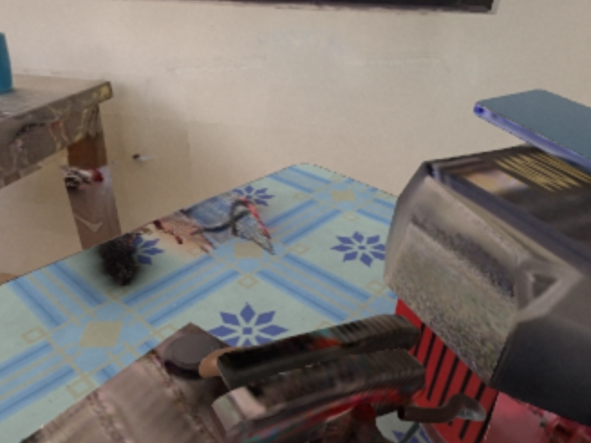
<question>For a 5 centimetres opening, is the black clamp @ (x=309, y=378) narrow enough?
[A] Yes [B] No</question>
<answer>A</answer>
<question>Not the pixel distance, the real one: how far is the black clamp @ (x=309, y=378) from the black housing @ (x=555, y=254)?
[A] 15.0 centimetres [B] 31.7 centimetres</question>
<answer>A</answer>
